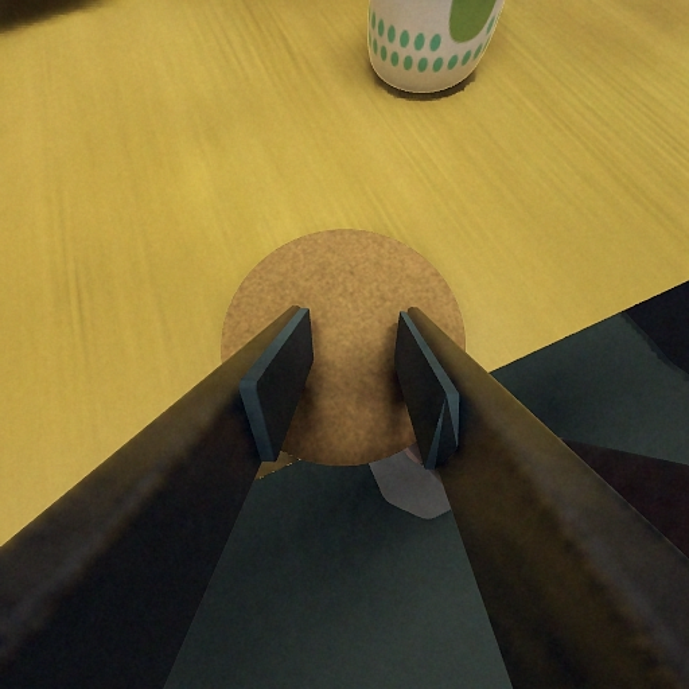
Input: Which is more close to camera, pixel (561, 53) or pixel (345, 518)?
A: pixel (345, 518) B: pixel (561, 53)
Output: B
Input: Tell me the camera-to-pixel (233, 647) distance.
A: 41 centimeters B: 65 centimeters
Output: B
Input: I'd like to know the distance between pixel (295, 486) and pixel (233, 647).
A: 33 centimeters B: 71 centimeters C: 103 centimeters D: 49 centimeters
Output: D
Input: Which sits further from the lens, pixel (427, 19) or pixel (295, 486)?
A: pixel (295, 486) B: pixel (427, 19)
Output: A
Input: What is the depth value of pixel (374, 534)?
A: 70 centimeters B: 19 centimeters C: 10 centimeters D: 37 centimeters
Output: A
